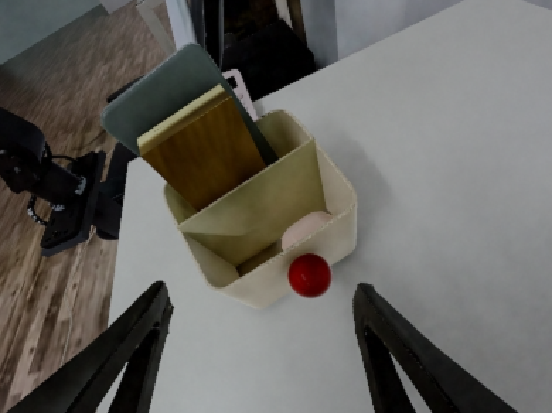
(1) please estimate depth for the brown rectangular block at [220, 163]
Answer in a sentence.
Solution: In camera coordinates, the brown rectangular block at [220, 163] has a depth of 16.5 centimeters.
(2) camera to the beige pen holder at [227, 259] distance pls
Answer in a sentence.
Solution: The depth of the beige pen holder at [227, 259] is 23.6 centimeters.
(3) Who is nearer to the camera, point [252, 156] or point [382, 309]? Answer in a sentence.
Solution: From the camera's viewpoint, the closer of point [252, 156] and point [382, 309] is point [382, 309].
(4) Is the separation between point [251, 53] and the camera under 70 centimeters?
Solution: no
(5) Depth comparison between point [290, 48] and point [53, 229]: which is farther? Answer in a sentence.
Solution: Given point [290, 48] and point [53, 229], the farther one from the lens is point [290, 48].
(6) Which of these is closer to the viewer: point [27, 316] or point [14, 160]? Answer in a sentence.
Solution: Looking at point [27, 316] and point [14, 160], the camera sits closer to point [14, 160].
